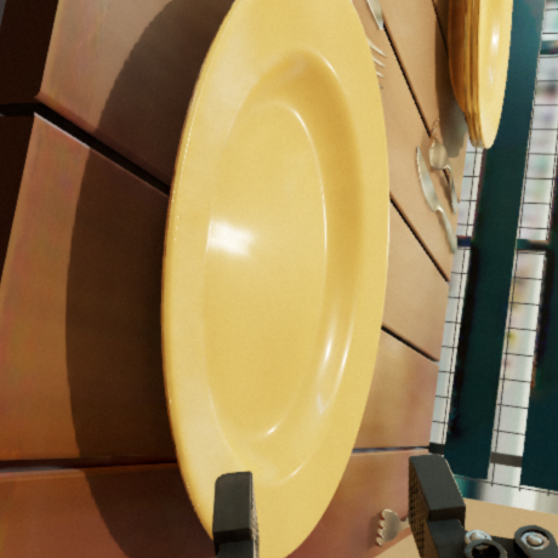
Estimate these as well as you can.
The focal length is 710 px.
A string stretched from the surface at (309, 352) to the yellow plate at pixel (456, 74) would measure 36.8 cm.
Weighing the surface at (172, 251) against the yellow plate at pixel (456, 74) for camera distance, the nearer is the surface at (172, 251).
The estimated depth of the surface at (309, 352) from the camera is 33.8 cm.
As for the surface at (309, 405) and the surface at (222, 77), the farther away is the surface at (309, 405).
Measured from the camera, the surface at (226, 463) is 22.9 cm away.
